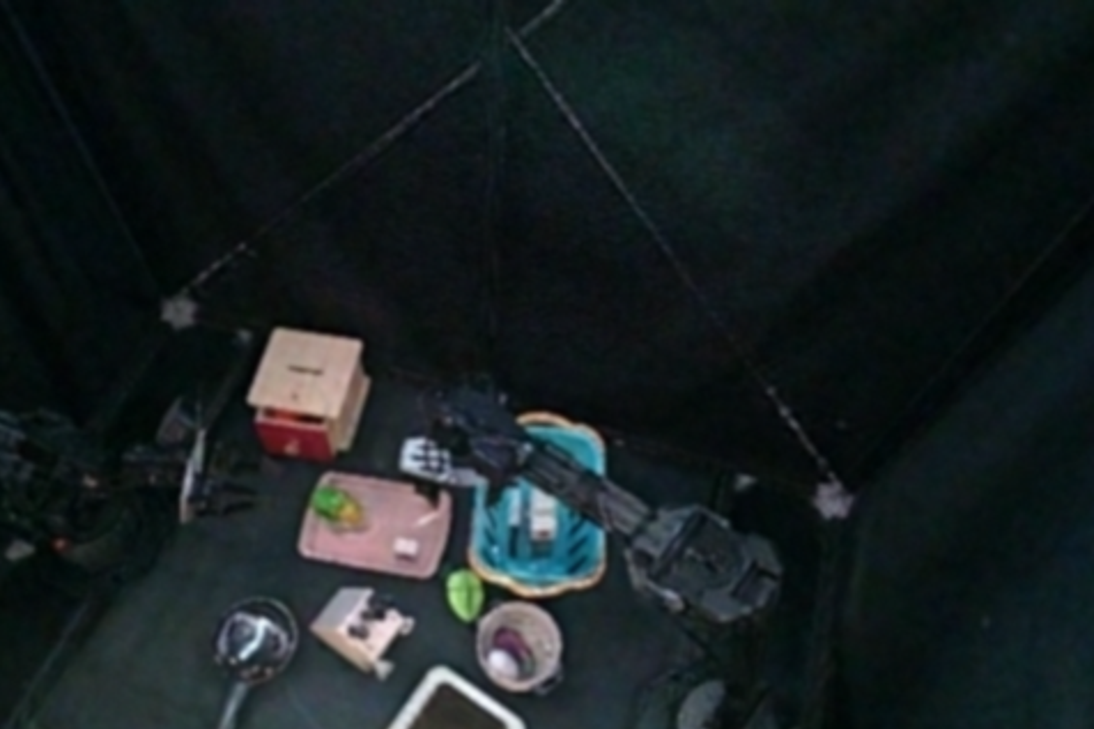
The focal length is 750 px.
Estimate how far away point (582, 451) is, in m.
1.138
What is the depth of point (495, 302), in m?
1.102
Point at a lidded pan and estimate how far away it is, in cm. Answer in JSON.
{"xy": [240, 633], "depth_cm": 103.0}
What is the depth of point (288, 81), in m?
0.897
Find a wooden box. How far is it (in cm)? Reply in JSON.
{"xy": [316, 389], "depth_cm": 118.0}
